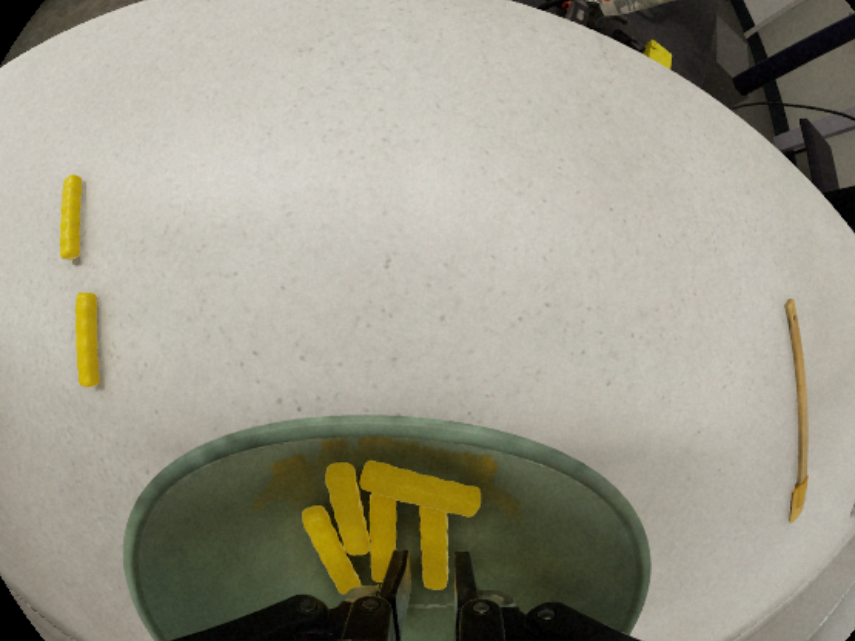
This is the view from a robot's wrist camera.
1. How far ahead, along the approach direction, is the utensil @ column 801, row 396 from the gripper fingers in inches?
Along where the gripper points, the separation between its tips and the utensil @ column 801, row 396 is 2.9 in.
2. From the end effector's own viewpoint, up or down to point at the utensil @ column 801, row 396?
Aiming the end effector at the utensil @ column 801, row 396 requires, in the camera image, a move up.
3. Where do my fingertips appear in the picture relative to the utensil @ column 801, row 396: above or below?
The fingertips appear below the utensil @ column 801, row 396 in the picture.
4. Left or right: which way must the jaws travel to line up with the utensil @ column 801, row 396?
The side of the gripper that the utensil @ column 801, row 396 is on is the right.
